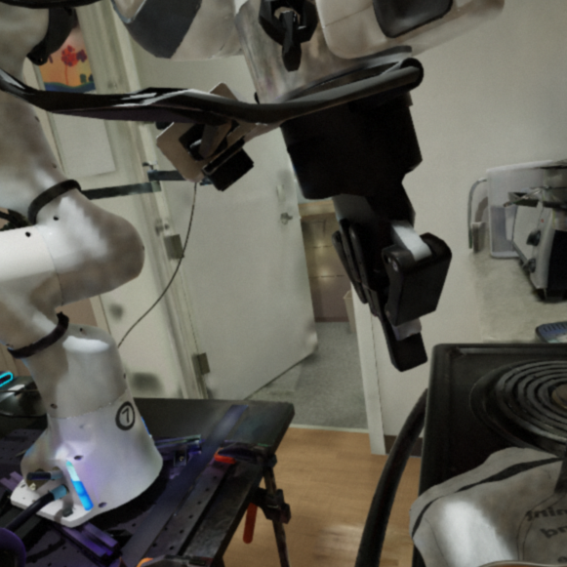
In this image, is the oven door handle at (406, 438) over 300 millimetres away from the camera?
Yep
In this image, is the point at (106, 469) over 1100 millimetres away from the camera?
Nope
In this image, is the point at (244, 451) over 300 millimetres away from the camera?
Yep
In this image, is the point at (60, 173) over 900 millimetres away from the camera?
Nope
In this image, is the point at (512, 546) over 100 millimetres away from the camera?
Yep
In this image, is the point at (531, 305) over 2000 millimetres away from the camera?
Nope
